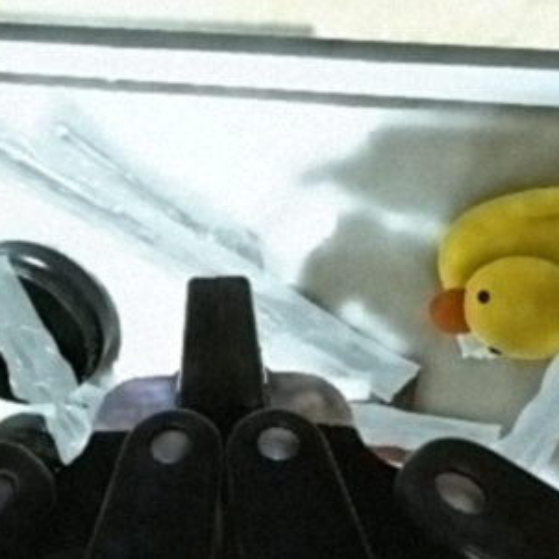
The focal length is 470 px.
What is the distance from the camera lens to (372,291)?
0.254 m

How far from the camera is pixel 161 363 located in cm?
28.0

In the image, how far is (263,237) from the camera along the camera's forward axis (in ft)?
0.788

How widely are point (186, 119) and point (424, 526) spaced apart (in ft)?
0.647

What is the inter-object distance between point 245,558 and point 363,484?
0.019m

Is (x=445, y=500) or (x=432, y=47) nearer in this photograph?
(x=445, y=500)

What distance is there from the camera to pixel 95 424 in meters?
0.063

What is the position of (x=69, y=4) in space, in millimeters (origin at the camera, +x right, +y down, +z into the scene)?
(-56, -74, 116)

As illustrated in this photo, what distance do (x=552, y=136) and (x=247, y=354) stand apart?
200 mm

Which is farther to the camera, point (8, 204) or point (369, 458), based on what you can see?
point (8, 204)

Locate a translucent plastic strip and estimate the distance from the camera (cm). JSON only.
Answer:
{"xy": [165, 250], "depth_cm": 23.5}

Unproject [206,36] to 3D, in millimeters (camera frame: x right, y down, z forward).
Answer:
(-24, -80, 148)

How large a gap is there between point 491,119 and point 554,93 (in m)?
0.056

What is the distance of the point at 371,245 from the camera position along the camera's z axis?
0.792 ft

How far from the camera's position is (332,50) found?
0.494ft

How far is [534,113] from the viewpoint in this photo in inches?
8.34

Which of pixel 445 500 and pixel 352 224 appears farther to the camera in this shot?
pixel 352 224

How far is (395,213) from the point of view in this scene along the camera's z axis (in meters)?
0.234
